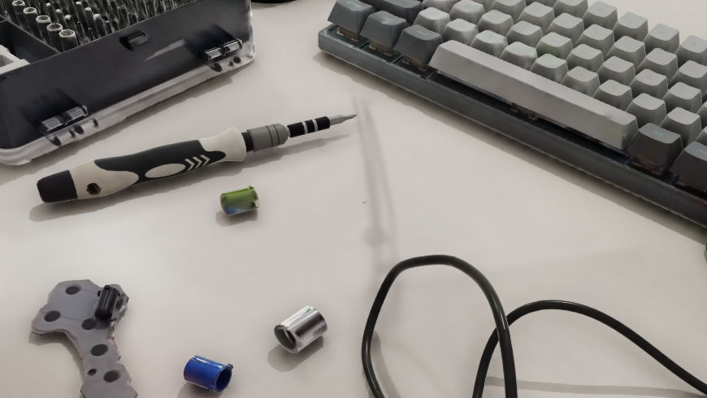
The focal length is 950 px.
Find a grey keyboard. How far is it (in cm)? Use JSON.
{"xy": [560, 80], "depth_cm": 49.2}
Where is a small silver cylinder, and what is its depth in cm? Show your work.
Pixel: (300, 334)
Edge pixels: (280, 343), (321, 315)
Size in pixels = sqrt((321 - 280)^2 + (343 - 315)^2) = 50 px
True size: about 1.9 cm
Depth = focal length * true size / size in pixels = 950 * 1.9 / 50 = 36.1 cm
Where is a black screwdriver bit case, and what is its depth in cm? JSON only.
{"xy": [171, 2], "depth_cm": 49.8}
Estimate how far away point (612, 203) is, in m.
0.457
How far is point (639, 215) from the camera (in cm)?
45.1
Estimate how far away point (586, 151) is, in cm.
46.2
